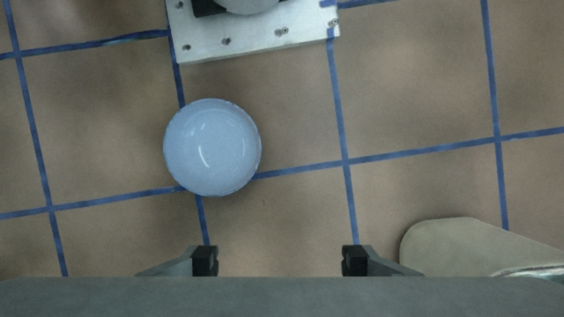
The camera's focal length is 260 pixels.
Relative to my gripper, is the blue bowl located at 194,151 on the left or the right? Left
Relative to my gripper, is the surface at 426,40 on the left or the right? Right
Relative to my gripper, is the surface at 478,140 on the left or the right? Right
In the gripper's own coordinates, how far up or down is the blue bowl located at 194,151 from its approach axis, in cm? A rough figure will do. Up by 4 centimetres
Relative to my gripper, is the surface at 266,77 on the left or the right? Left
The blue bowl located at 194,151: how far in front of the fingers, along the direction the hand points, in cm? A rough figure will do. 27 centimetres
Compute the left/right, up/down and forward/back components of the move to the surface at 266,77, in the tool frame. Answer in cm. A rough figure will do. Left by 2 centimetres, up by 16 centimetres, forward by 28 centimetres
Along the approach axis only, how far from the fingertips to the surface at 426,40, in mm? 279 millimetres
